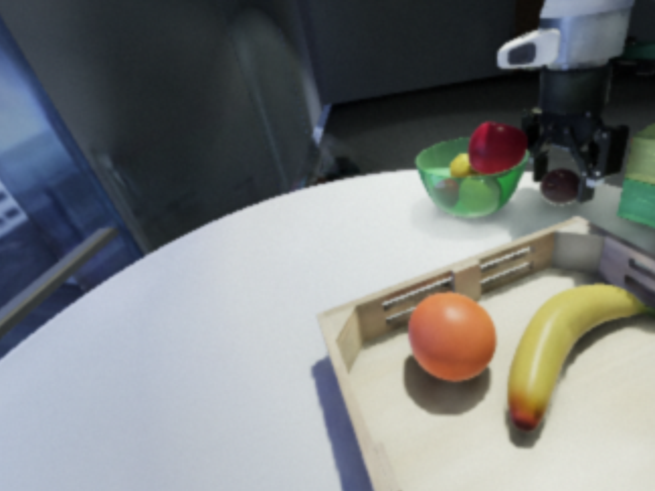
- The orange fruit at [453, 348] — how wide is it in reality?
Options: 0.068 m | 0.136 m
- 0.068 m
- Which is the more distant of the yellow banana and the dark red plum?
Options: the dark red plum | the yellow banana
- the dark red plum
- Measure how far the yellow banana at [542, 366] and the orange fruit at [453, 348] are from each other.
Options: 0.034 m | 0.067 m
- 0.067 m
